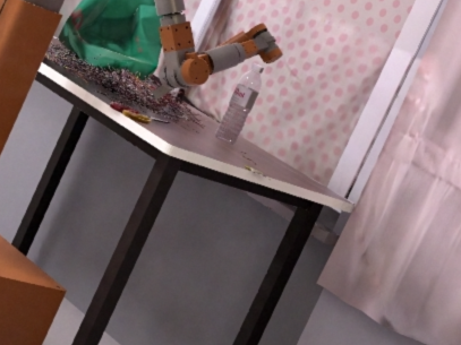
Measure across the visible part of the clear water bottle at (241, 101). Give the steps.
Real size ≈ 20.8 cm
Endpoints: (224, 141), (256, 71)
Size in the image = √((256 - 224)² + (141 - 71)²) = 77 px
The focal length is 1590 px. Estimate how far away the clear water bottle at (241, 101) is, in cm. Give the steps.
Depth = focal length × real size / size in the image = 1590 × 20.8 / 77 = 429.5 cm
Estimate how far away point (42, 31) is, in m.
4.02
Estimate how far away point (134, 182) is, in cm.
496.6
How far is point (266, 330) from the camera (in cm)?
439.5
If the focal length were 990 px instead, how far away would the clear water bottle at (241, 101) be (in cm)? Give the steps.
Depth = focal length × real size / size in the image = 990 × 20.8 / 77 = 267.4 cm
